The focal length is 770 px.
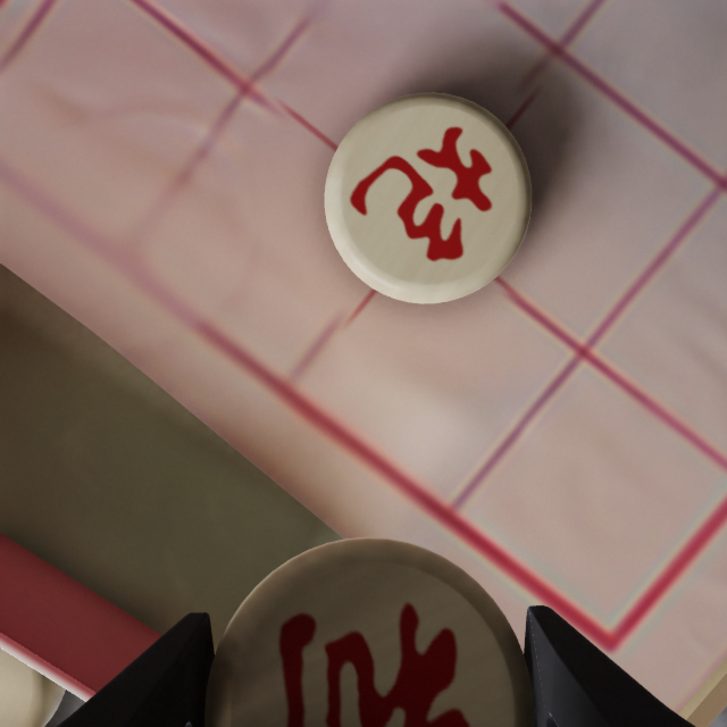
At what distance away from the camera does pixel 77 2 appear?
0.181 metres

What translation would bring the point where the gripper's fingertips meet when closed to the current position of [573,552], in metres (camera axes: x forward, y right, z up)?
(0.073, 0.050, -0.005)

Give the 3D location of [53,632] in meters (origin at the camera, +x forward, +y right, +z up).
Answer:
(0.168, -0.067, -0.058)

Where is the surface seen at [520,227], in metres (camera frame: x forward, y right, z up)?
(0.167, 0.034, 0.029)

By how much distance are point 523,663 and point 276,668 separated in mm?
34

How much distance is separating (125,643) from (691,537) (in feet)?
0.447

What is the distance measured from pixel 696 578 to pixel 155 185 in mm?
160

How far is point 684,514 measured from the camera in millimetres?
185

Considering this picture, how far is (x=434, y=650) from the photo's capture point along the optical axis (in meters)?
0.107

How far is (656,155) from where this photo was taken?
181 mm

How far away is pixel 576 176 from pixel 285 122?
0.228 feet

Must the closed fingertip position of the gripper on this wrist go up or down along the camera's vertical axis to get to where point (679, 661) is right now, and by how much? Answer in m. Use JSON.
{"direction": "down", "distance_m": 0.031}

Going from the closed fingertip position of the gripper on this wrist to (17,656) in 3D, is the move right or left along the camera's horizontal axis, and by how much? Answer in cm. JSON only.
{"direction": "left", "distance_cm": 7.2}

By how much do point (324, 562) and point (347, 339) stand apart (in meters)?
0.082

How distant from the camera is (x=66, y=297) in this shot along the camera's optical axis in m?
0.185

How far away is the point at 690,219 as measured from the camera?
181 millimetres

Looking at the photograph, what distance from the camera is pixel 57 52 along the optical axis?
0.597 ft

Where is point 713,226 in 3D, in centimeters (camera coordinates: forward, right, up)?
(18.1, 8.2, 3.2)

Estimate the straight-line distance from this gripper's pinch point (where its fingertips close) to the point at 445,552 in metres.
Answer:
0.076

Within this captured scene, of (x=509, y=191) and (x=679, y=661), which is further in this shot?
(x=679, y=661)

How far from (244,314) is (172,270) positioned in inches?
0.79

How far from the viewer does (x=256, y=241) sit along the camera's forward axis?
18.3 centimetres

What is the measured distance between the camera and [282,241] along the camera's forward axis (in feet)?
0.601

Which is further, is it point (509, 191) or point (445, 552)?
point (445, 552)
